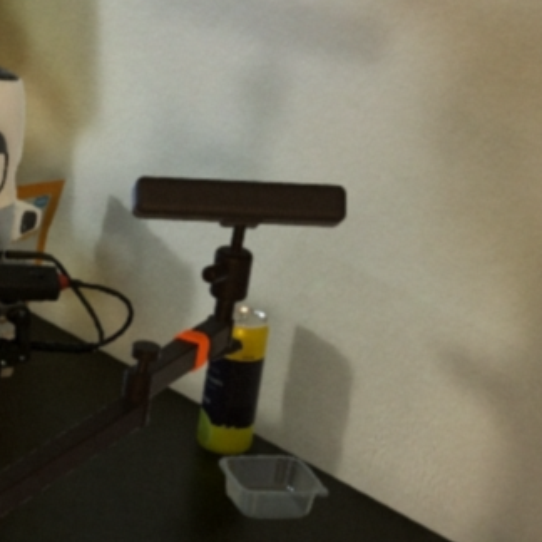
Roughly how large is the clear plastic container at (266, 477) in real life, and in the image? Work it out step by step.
True span ≈ 9.8 cm
Edge pixels: (226, 486), (324, 486)
Span in the image = 324 − 226 = 98 px
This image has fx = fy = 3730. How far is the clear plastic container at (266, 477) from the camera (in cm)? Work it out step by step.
Depth = focal length × true span / span in the image = 3730 × 9.8 / 98 = 373.0 cm
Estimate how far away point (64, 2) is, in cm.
400.9
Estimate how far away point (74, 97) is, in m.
4.022
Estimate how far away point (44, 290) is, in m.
3.559
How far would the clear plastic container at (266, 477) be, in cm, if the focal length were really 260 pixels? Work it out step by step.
Depth = focal length × true span / span in the image = 260 × 9.8 / 98 = 26.0 cm
